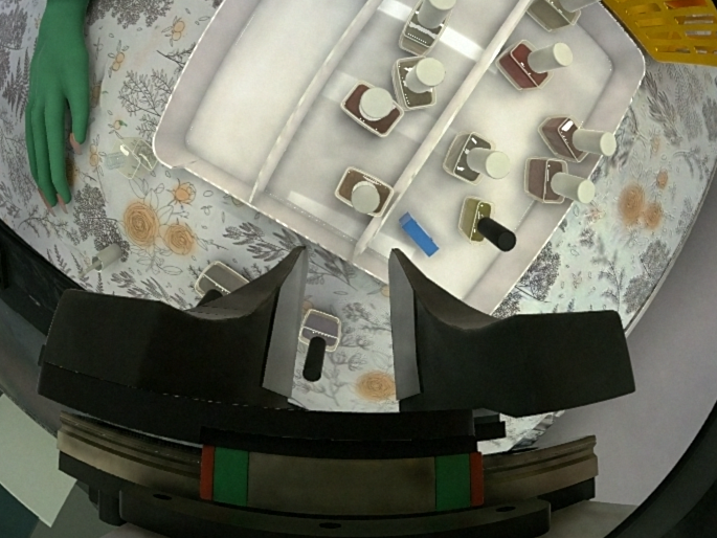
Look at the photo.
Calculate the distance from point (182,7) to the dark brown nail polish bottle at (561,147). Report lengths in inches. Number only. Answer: 12
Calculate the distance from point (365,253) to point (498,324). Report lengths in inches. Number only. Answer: 8
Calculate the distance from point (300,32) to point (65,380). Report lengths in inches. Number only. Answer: 9
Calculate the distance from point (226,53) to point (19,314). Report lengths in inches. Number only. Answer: 18
